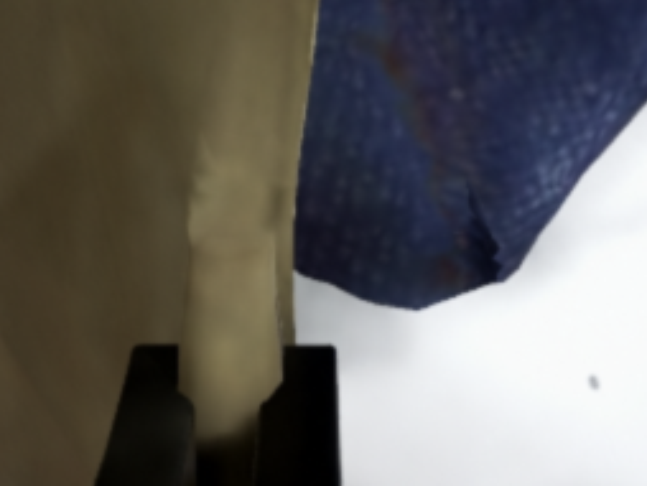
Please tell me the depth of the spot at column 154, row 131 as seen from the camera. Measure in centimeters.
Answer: The depth is 14.4 cm.
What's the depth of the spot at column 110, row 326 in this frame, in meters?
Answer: It's 0.182 m away.
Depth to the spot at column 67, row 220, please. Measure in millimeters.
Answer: 183 mm.
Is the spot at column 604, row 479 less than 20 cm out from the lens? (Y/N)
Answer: N.
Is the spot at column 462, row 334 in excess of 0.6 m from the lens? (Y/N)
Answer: N.
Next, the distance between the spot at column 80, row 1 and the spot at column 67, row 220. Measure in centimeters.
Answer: They're about 3.5 cm apart.
